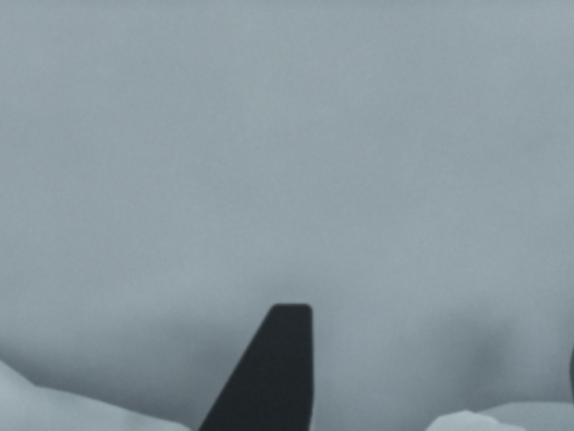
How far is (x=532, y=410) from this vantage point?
0.10 m

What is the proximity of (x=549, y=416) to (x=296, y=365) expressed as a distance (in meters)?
0.04

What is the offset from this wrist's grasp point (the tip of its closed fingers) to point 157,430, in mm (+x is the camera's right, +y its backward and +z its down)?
(-32, -17, 14)

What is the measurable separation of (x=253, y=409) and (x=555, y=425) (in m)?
0.04

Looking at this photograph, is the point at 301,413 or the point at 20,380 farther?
the point at 20,380

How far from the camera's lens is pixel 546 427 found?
0.09 metres

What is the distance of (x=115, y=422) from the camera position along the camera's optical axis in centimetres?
10.5

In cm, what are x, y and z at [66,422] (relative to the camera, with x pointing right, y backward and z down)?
(-2.8, -10.6, 2.6)

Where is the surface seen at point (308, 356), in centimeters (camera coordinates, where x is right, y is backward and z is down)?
(0.2, -7.4, 1.2)

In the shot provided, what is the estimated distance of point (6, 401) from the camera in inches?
4.30

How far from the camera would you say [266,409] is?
67 mm

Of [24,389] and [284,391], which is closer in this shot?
[284,391]

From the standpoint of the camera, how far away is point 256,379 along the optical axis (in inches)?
2.79

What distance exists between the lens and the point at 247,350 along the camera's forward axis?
75 mm

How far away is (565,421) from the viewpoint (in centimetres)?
9.5

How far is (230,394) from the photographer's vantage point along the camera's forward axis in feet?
0.23

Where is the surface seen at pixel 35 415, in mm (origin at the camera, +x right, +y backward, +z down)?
(-32, -108, 26)

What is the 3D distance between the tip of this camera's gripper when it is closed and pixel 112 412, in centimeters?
4.5

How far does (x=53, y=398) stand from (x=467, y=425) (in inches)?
2.59

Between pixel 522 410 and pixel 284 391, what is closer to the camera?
pixel 284 391

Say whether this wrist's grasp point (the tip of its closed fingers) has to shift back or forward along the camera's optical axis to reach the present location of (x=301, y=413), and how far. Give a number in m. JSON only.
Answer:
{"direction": "back", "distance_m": 0.020}

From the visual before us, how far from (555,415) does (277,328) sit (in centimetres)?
3.9
